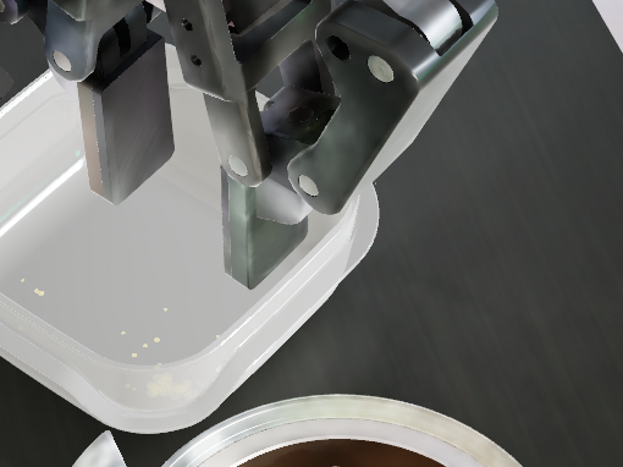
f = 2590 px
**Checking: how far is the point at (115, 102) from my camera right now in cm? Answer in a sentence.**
The photo places the point at (115, 102) at a depth of 56.1 centimeters.

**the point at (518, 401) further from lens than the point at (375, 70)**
yes

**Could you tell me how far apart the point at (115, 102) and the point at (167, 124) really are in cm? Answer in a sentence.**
The straight-line distance between the point at (115, 102) and the point at (167, 124) is 2.6 centimeters.

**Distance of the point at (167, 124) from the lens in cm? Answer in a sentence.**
In this image, the depth of the point at (167, 124) is roughly 58.5 centimeters.

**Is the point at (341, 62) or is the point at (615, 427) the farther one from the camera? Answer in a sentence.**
Between the point at (341, 62) and the point at (615, 427), the more distant from the lens is the point at (615, 427).

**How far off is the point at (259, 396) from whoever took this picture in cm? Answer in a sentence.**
Relative to the camera, the point at (259, 396) sits at a depth of 58.2 centimeters.

